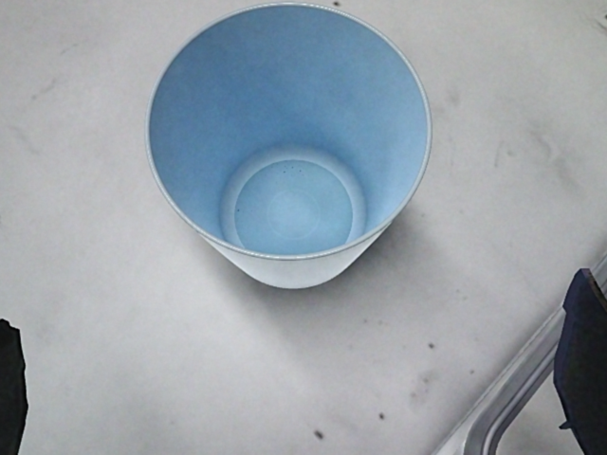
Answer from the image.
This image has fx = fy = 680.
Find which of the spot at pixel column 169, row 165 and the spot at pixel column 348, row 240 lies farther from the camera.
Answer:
spot at pixel column 348, row 240
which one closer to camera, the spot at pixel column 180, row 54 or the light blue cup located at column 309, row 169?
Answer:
spot at pixel column 180, row 54
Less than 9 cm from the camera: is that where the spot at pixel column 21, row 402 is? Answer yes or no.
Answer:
no
